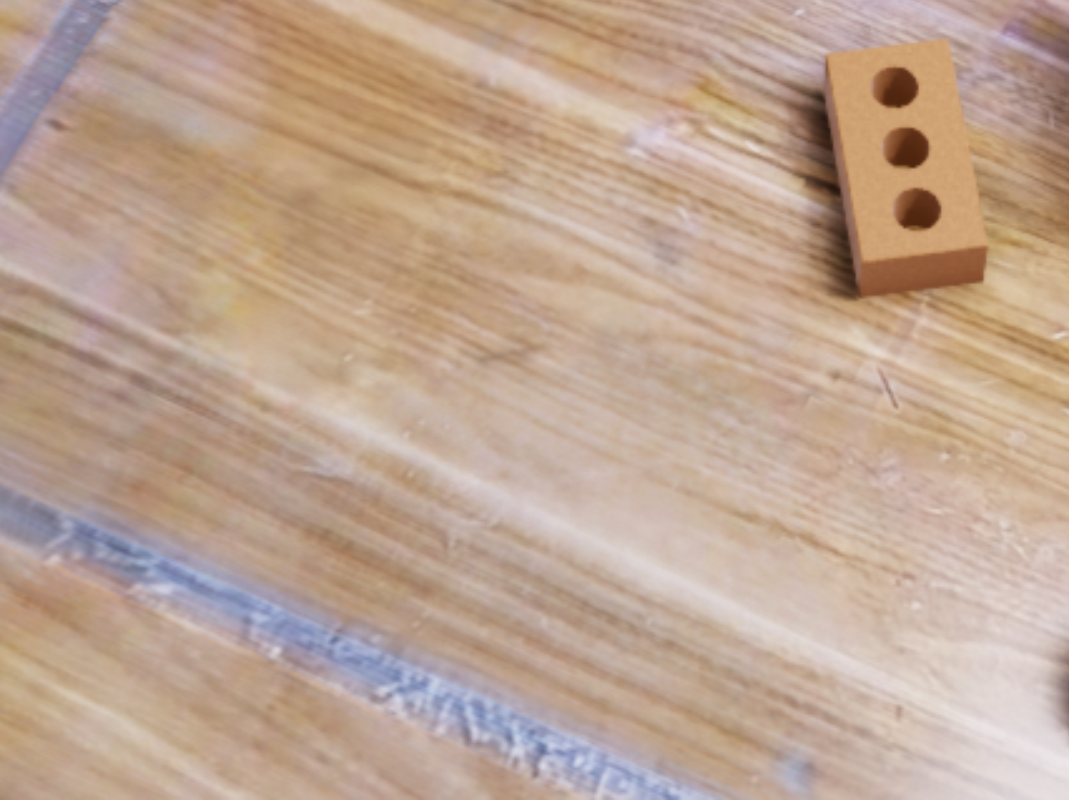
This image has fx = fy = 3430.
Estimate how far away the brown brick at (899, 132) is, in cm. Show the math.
Real size ~ 10.4 cm
Edges: (884, 45), (926, 287)
Size in pixels = sqrt((926 - 884)**2 + (287 - 45)**2) = 246 px
Distance from the camera = focal length * real size / size in pixels = 3430 * 10.4 / 246 = 145.0 cm
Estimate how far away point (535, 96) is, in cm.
145.4
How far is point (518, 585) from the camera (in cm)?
135.7
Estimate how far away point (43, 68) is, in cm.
145.2
